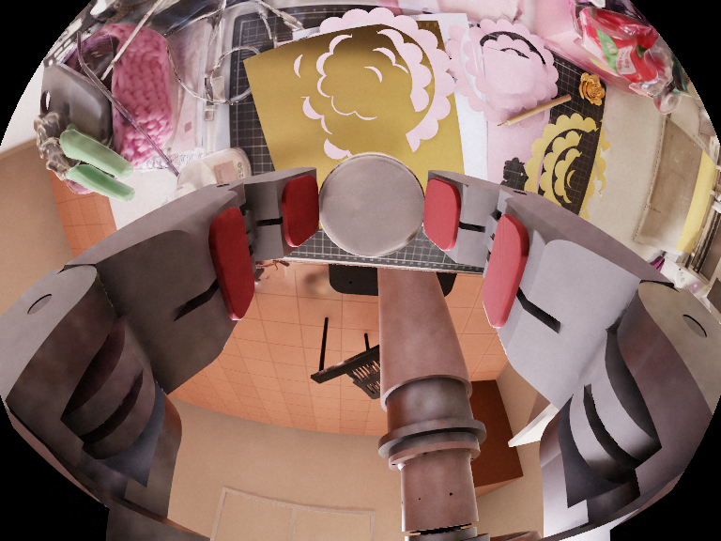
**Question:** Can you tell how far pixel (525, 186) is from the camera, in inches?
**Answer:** 10.3

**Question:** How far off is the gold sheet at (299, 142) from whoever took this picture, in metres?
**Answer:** 0.249

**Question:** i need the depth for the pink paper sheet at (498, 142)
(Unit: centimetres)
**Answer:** 23.8

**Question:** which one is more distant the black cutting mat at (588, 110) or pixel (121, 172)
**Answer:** black cutting mat at (588, 110)

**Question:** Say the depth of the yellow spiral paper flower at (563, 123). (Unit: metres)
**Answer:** 0.212

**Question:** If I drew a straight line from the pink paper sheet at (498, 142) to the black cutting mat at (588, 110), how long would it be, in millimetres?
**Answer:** 153

